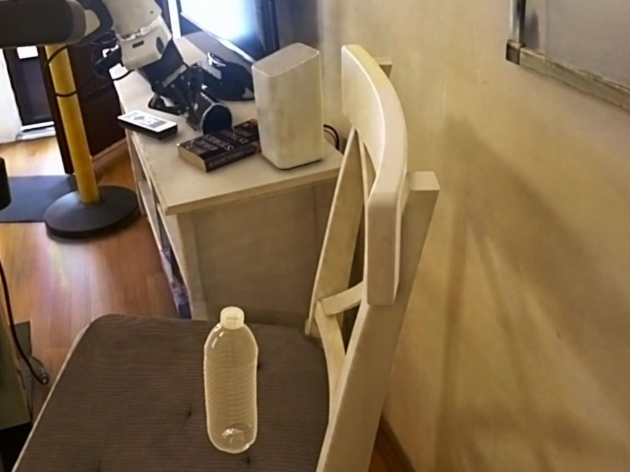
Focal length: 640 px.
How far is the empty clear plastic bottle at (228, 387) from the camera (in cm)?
77.8
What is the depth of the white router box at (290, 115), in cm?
120.1
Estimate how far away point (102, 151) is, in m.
2.808
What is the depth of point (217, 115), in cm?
134.1
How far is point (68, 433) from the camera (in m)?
0.849
